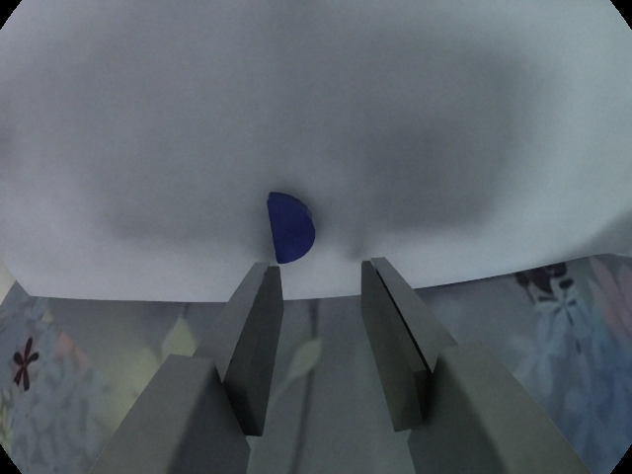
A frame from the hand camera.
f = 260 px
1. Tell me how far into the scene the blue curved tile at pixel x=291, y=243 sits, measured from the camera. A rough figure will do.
8 cm
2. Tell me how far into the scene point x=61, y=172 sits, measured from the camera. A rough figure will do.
6 cm
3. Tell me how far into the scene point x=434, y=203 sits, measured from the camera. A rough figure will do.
8 cm
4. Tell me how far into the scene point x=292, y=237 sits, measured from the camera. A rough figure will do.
8 cm
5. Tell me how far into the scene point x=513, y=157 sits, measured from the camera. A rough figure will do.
7 cm
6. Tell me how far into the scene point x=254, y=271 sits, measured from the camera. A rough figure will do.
6 cm
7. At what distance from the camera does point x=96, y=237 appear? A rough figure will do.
8 cm
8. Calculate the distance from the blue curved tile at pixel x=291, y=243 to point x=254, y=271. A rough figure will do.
2 cm
